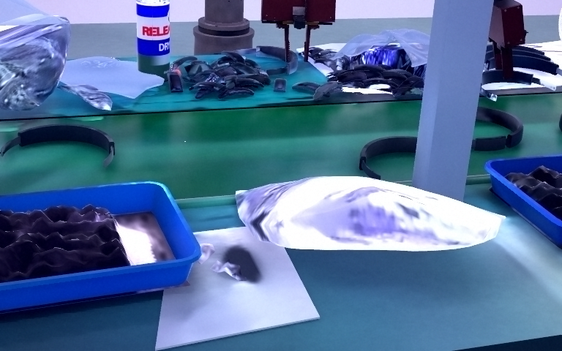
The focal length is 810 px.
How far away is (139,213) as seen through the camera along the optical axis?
42.83 inches

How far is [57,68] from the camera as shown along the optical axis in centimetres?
149.8

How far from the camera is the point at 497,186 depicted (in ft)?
3.95

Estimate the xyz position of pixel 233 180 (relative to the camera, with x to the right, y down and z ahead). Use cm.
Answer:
(-7.3, 0.7, 124.8)

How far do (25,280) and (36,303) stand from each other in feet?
0.13

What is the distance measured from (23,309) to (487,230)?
1.704 ft

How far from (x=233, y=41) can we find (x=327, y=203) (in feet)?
3.87

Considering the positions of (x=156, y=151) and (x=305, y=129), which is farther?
(x=305, y=129)

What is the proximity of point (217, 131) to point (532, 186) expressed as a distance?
0.55 m

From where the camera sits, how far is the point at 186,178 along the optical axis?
124.4 centimetres

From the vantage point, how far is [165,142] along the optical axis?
4.520 feet

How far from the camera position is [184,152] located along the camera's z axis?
1340 mm

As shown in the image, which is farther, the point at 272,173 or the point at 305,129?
the point at 305,129

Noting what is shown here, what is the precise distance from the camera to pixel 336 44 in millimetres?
2009

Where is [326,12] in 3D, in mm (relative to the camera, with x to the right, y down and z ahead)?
(99, -358, 1779)

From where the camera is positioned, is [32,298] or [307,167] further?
[307,167]

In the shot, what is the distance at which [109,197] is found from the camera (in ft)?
3.55
